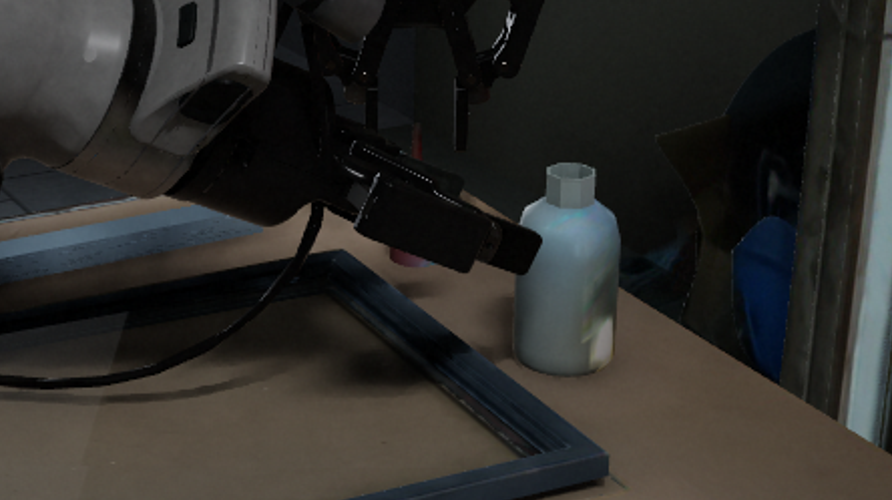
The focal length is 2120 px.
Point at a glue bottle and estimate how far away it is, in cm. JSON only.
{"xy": [585, 254], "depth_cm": 103.9}
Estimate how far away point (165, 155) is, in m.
0.907
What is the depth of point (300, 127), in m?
0.940
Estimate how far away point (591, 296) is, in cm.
105.0
